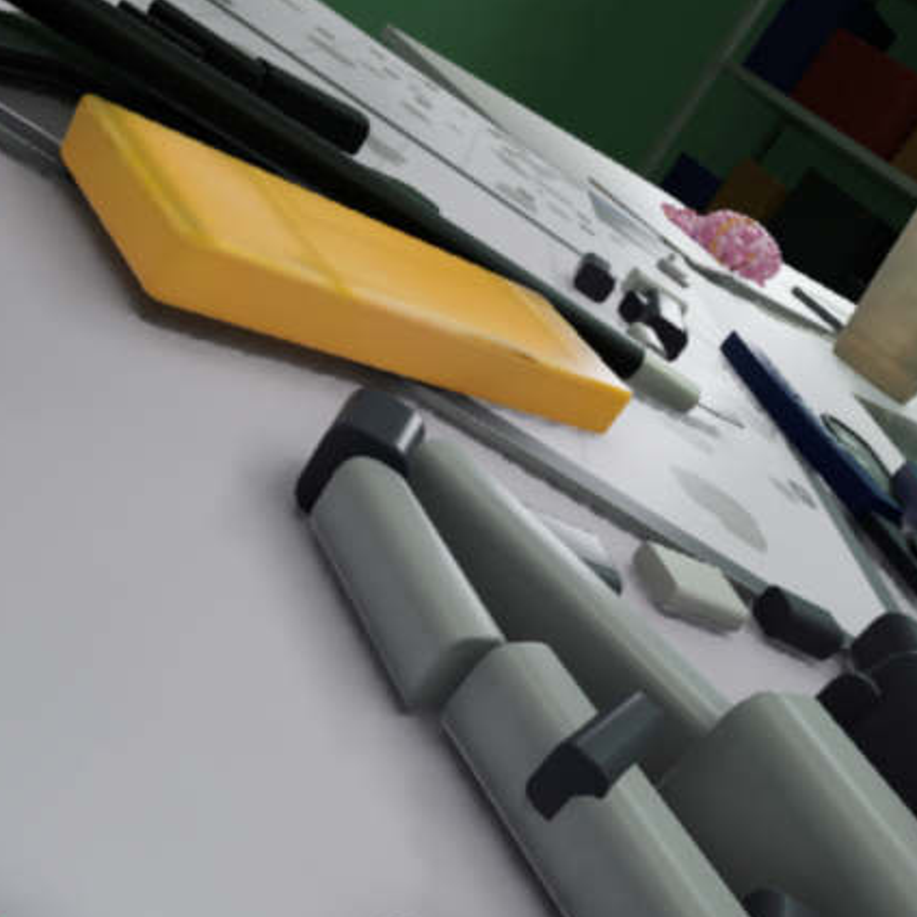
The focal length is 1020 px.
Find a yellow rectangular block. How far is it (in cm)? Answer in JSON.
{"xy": [195, 215], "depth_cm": 11.3}
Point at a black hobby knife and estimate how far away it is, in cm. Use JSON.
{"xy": [271, 141], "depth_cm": 15.8}
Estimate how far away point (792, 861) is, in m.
0.08
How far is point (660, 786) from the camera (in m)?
0.09
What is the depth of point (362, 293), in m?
0.13
